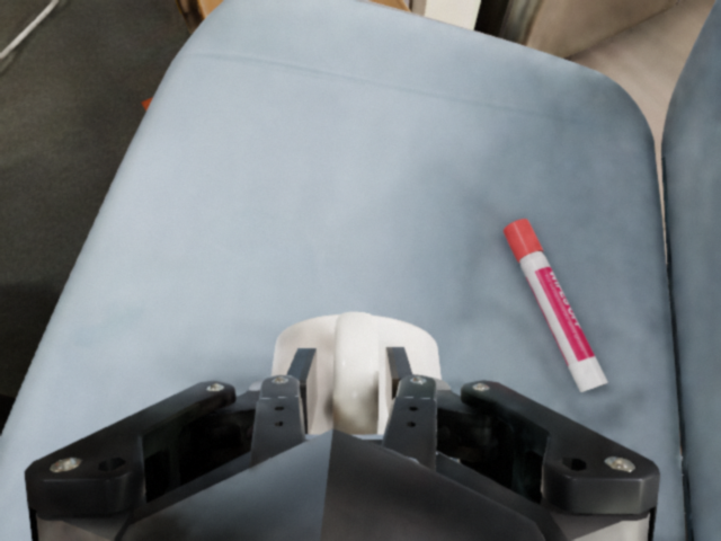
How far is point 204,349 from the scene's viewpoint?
1.028 feet

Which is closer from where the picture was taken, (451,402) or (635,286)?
(451,402)

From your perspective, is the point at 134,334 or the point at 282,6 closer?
the point at 134,334

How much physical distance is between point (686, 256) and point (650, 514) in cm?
28.3

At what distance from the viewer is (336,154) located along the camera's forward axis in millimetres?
373

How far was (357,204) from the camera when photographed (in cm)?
35.9

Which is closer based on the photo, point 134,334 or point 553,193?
point 134,334

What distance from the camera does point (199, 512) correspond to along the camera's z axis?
0.064 metres

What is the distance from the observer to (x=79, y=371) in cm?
31.0

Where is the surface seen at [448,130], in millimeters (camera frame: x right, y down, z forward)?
(67, -107, 380)

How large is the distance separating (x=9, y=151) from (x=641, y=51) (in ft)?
4.959

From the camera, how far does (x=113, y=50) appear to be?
123.9cm

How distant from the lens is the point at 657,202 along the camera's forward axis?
1.219ft

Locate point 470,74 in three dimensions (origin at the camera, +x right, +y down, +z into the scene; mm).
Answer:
(85, -151, 385)

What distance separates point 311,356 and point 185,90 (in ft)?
0.963

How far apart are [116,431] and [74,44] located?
1432mm

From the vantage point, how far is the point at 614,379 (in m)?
0.311
